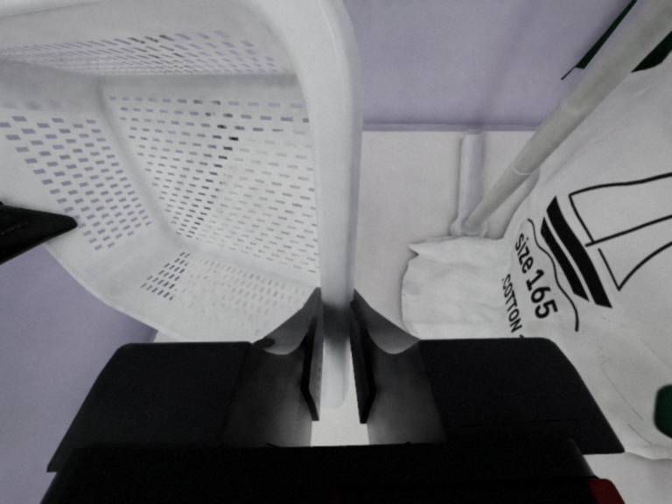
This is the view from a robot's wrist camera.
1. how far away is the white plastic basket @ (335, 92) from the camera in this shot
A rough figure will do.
Relative to the camera, the white plastic basket @ (335, 92) sits at a depth of 6 centimetres.
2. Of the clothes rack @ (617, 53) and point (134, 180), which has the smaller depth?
Of the clothes rack @ (617, 53) and point (134, 180), the camera is closer to the clothes rack @ (617, 53).
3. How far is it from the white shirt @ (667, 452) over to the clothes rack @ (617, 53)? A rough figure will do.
Between the white shirt @ (667, 452) and the clothes rack @ (617, 53), the distance is 42 centimetres.
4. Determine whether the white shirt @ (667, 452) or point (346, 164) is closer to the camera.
Of the white shirt @ (667, 452) and point (346, 164), the one in front from the camera's view is point (346, 164).
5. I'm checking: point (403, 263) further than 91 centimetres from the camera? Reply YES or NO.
NO
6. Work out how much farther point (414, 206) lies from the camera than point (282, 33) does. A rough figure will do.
Behind point (282, 33), at a greater camera distance, sits point (414, 206), by 39 centimetres.
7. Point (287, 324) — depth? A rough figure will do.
Measured from the camera, point (287, 324) is 9 centimetres away.
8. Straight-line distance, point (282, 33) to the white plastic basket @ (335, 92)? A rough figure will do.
The direct distance between point (282, 33) and the white plastic basket @ (335, 92) works out to 2 centimetres.
